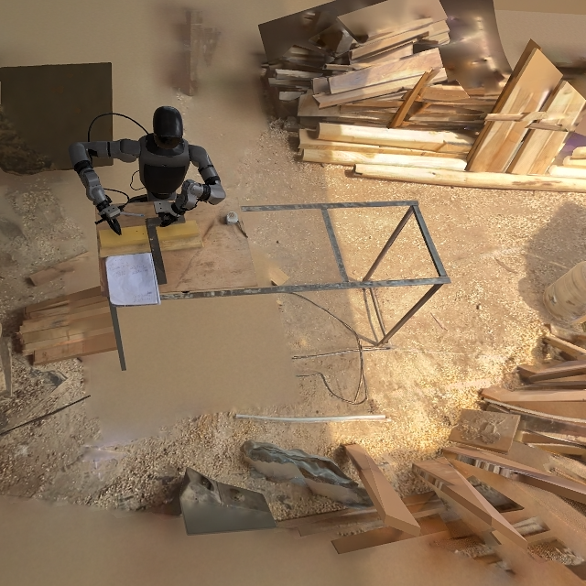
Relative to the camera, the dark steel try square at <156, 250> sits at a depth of 2.04 m.
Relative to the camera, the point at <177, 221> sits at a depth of 2.05 m.
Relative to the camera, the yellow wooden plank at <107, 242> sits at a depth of 2.01 m.
